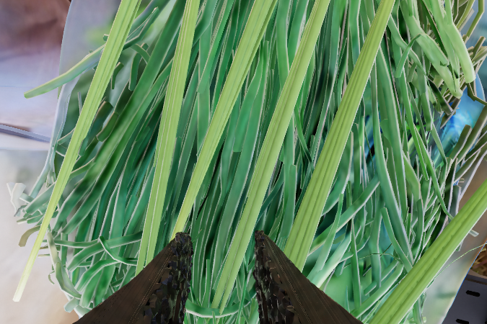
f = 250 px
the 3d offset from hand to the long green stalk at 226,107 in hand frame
Right by 0.1 centimeters, up by 3.5 centimeters, forward by 7.8 centimeters
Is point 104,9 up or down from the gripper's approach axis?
Up
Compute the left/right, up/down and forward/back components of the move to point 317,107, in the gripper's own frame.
Right by 7.1 centimeters, up by 2.5 centimeters, forward by 11.8 centimeters
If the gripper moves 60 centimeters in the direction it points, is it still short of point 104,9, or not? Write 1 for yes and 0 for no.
0
